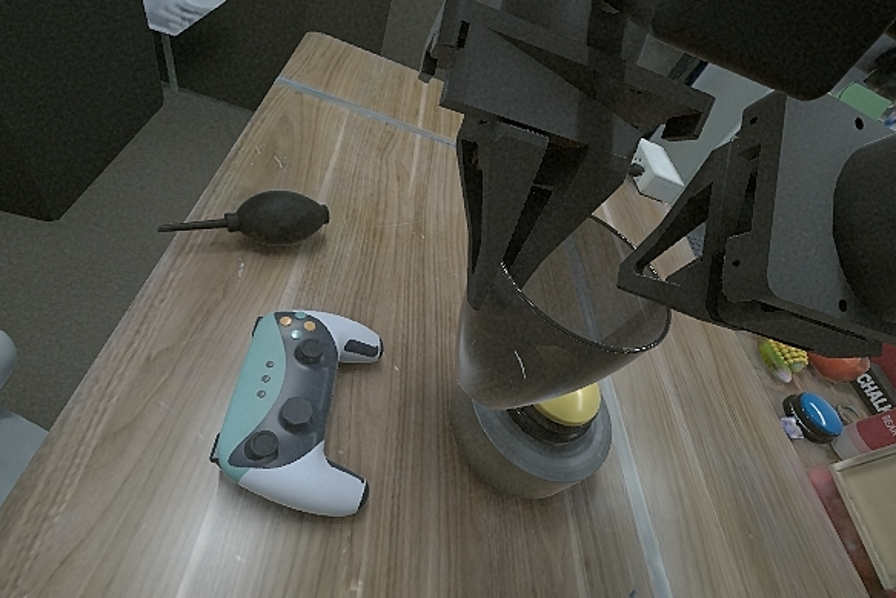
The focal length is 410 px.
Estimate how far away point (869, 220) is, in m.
0.111
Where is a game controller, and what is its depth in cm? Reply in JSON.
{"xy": [260, 418], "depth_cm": 27.4}
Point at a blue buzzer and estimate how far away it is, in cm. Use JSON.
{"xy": [810, 411], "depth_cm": 65.8}
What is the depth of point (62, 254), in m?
1.254
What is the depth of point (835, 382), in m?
0.767
